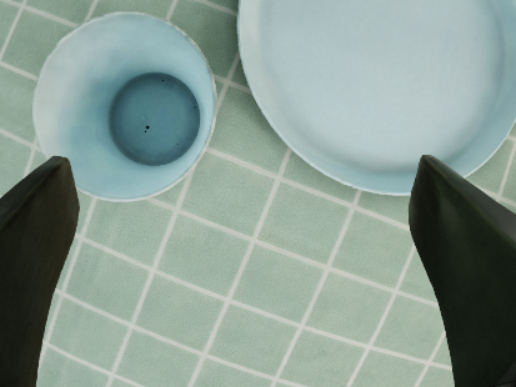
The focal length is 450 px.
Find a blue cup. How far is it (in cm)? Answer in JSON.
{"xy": [143, 137], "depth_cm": 24.8}
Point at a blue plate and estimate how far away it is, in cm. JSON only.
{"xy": [434, 71], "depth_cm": 24.6}
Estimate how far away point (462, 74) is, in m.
0.246
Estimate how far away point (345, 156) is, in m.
0.243
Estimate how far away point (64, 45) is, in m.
0.174
